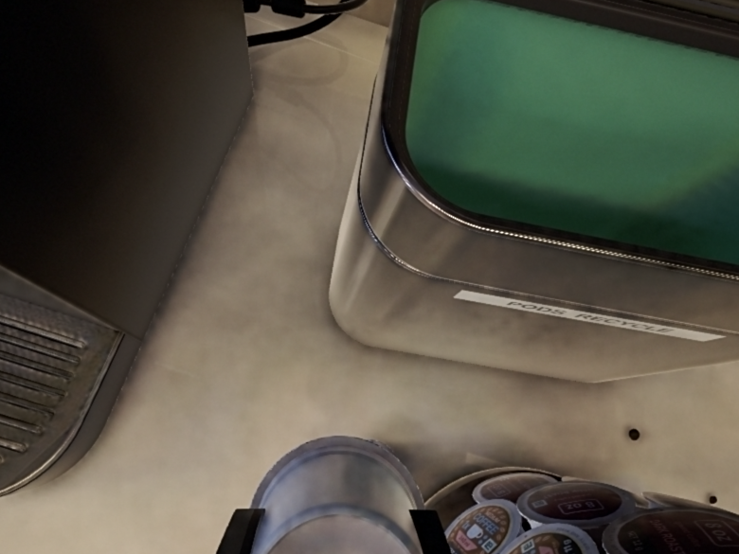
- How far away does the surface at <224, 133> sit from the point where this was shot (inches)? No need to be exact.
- ~14 in
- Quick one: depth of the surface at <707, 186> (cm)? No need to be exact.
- ~29 cm
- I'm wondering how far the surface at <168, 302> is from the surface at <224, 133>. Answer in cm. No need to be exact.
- ~13 cm
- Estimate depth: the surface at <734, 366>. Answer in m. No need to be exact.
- ~0.39 m
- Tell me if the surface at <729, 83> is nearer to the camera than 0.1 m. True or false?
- false
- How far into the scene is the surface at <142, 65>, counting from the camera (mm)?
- ~215 mm
